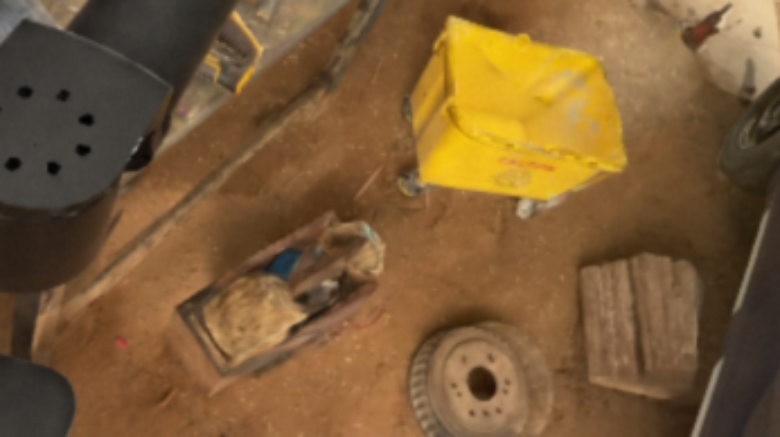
[request] Figure out whether the yellow mop bucket or the tool crate is nearer the camera. Answer in a sentence.
[reply] The tool crate is closer.
[request] What length does the tool crate have? Tell me briefly.
[reply] 0.47 meters or so.
[request] 0.3 meters wide hole, the tool crate pass or not
Answer yes or no.
[reply] yes
[request] Estimate the real-world distance between the tool crate seen at 208,348 and the yellow mop bucket seen at 517,122. Answer in a sentence.
[reply] I get 1.12 meters.
